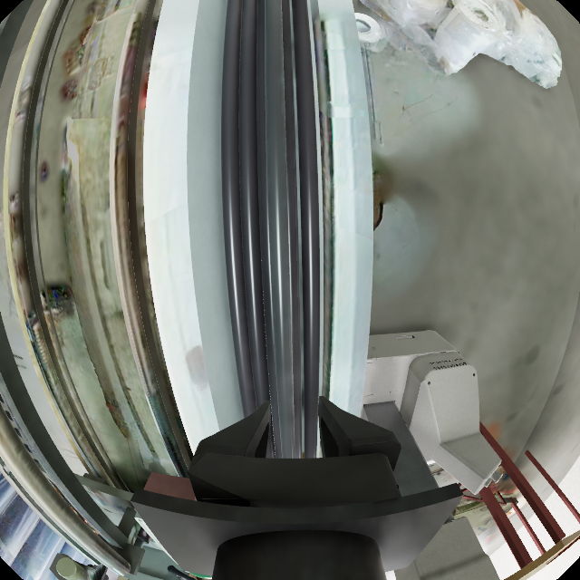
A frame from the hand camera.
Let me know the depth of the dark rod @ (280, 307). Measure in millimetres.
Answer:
about 209 mm
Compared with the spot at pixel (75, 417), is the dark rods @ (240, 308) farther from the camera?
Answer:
no
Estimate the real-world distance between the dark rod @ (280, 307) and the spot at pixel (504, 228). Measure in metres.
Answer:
about 1.277 m
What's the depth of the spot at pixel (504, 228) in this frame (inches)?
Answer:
about 37.6 in
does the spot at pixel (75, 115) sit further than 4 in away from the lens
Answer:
yes
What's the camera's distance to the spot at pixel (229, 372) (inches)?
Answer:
about 9.0 in
